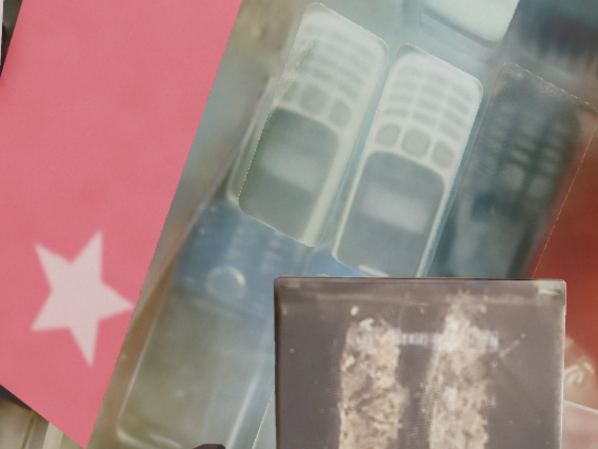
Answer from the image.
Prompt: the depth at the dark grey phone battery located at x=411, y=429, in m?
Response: The camera is 0.112 m from the dark grey phone battery located at x=411, y=429.

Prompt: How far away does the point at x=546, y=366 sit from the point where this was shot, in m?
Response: The depth is 0.108 m.

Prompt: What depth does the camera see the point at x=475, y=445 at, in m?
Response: It's 0.109 m away.

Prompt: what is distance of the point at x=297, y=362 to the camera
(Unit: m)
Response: Its depth is about 0.118 m.

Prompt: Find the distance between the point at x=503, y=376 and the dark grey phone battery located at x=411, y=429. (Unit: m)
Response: approx 0.022 m

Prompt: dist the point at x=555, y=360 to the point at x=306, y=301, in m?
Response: 0.053 m

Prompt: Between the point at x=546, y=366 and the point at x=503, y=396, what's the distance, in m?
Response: Estimated: 0.011 m.

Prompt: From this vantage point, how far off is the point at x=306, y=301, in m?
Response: It's 0.118 m away.

